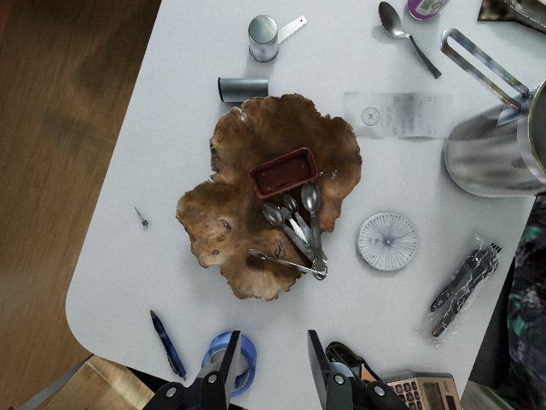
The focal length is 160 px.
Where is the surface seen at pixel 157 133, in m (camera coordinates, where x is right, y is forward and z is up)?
(-0.214, 0.294, 0.132)

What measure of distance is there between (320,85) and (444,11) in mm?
259

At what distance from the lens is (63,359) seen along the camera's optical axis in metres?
1.052

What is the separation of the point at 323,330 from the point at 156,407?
29.9 centimetres

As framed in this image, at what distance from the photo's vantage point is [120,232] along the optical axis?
296 millimetres

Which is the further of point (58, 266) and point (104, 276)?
point (58, 266)

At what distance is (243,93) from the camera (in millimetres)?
264

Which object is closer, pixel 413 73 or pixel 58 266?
pixel 413 73

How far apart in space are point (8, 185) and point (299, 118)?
6.393 feet

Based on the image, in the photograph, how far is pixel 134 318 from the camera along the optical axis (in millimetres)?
298

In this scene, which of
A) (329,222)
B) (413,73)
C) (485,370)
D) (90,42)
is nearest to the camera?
(329,222)

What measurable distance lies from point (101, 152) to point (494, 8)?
5.535ft

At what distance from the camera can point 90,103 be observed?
1035 millimetres

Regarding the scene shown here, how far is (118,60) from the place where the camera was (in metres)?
1.030

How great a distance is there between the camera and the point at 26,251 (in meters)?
1.048

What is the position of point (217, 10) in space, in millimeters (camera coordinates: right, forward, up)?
(-102, 290, 355)

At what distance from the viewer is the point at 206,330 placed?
0.296 meters

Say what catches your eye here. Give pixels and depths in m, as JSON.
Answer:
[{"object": "steel pot", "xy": [482, 165], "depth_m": 0.235}, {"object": "till receipt", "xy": [402, 109], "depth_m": 0.287}, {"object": "spoons", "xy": [310, 243], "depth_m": 0.248}, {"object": "pen", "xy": [177, 362], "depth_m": 0.288}, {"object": "white round disc", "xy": [382, 252], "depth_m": 0.282}, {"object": "small spoon", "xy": [386, 9], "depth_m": 0.277}]
